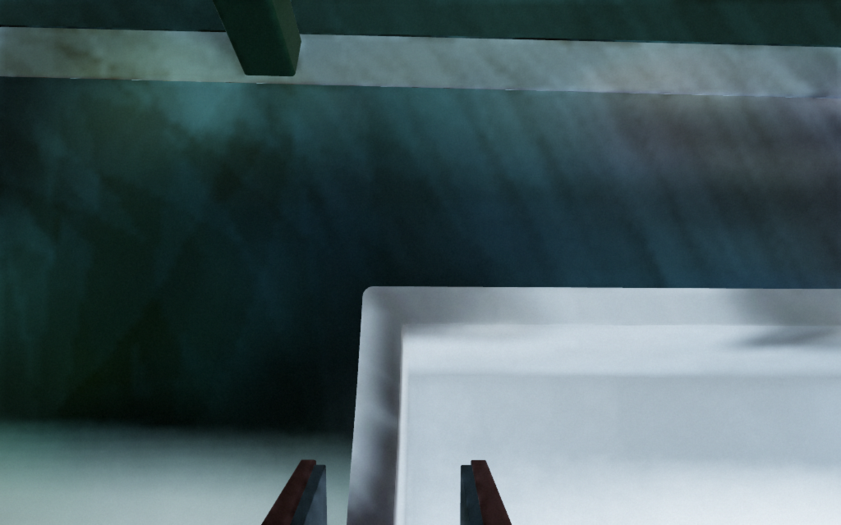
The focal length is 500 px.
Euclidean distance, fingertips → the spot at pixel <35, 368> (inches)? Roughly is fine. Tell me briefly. About 10 inches.
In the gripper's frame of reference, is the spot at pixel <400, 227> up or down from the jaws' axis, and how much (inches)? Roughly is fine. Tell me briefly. You'd move 3 inches up.
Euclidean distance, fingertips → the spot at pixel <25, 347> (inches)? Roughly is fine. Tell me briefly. About 10 inches.
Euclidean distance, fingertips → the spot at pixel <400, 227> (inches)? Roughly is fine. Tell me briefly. About 8 inches.
